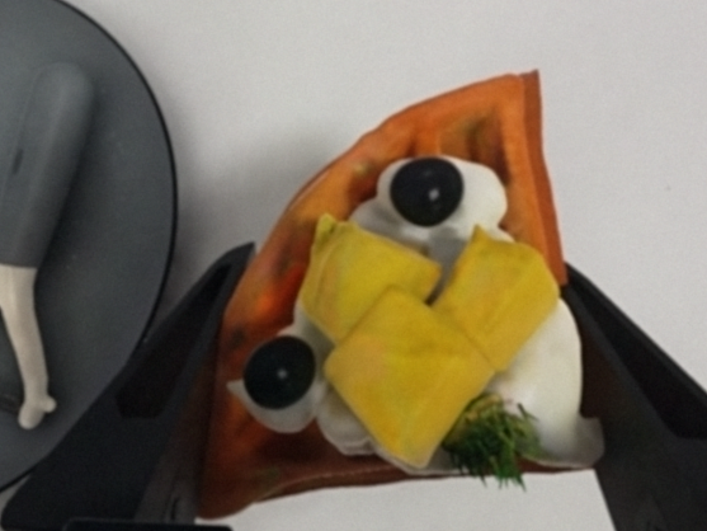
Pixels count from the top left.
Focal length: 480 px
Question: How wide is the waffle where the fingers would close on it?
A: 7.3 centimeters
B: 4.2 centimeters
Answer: A

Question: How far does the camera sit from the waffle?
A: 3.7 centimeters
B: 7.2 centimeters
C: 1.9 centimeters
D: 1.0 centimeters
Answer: B

